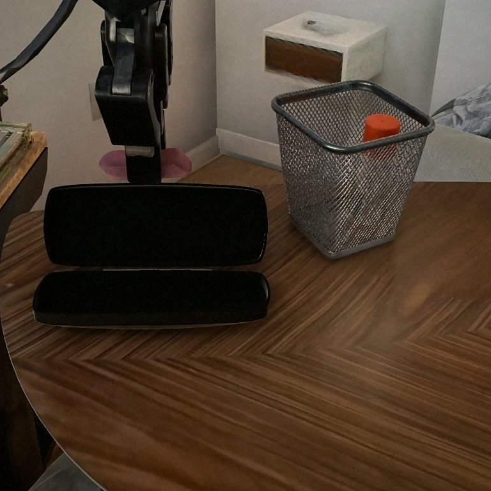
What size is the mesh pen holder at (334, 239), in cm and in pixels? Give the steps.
Actual span ≈ 13.7 cm
Edge pixels: (347, 80), (374, 246)
Apparent span = √((374 − 347)² + (246 − 80)²) = 168 px
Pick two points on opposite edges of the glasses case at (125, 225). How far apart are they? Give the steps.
Actual span ≈ 16.2 cm
Edge pixels: (43, 225), (268, 225)
Apparent span = 268 − 43 = 225 px
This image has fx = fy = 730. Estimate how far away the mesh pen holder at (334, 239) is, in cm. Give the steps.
Distance from the camera = focal length × actual span / apparent span = 730 × 13.7 / 168 = 59.5 cm
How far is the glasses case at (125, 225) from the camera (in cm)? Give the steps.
Distance from the camera = focal length × actual span / apparent span = 730 × 16.2 / 225 = 52.6 cm
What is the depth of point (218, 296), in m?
0.528
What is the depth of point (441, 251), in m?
0.603
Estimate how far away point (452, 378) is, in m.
0.484
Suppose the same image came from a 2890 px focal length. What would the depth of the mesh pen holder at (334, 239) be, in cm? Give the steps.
Distance from the camera = focal length × actual span / apparent span = 2890 × 13.7 / 168 = 235.7 cm
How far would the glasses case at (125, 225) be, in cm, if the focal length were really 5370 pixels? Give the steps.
Distance from the camera = focal length × actual span / apparent span = 5370 × 16.2 / 225 = 386.6 cm
